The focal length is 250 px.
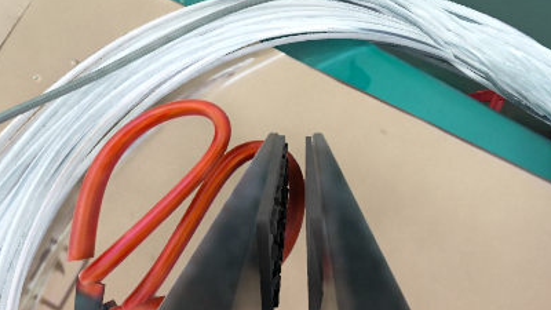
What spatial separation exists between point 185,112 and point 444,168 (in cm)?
14.7

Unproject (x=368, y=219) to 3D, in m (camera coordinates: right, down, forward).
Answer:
(0.057, 0.039, 0.146)

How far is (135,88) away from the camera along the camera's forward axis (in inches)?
6.05

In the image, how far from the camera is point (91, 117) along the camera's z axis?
154mm

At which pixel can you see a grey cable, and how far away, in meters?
(94, 76), 0.117 meters

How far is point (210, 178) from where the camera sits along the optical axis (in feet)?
0.315

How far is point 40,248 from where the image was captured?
0.561ft

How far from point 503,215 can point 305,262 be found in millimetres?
122

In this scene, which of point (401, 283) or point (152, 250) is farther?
point (152, 250)

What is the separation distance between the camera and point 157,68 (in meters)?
0.153

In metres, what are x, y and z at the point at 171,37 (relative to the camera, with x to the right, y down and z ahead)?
(-0.048, -0.056, 0.123)

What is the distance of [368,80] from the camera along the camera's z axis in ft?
0.540

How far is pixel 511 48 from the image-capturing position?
151 mm

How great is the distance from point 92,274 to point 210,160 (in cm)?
4.9

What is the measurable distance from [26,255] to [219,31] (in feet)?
0.544

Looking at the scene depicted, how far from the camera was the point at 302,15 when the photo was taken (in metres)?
0.158
